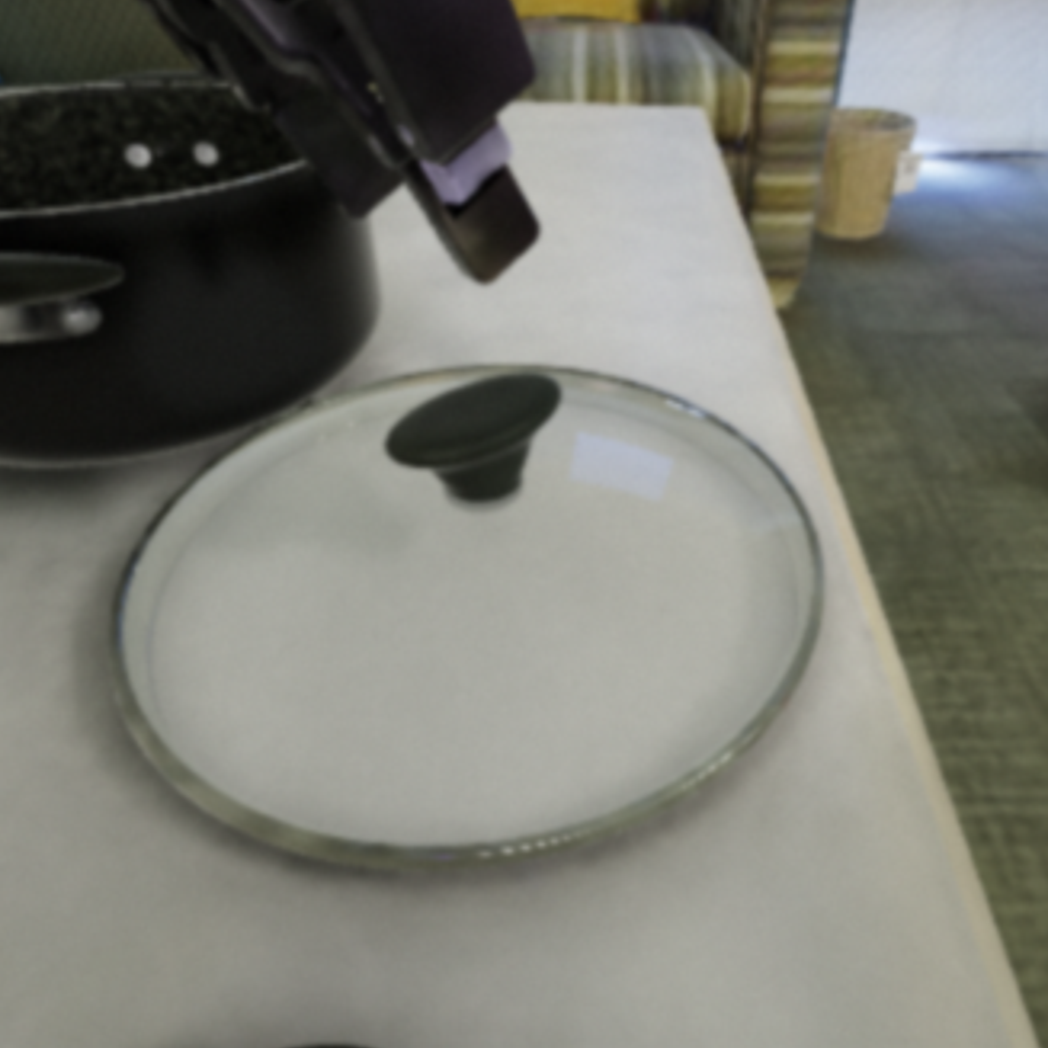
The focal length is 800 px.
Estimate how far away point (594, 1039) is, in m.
0.17
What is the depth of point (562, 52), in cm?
131.0
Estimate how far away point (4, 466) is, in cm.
32.9
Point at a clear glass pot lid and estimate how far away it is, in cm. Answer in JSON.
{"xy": [350, 623], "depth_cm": 22.3}
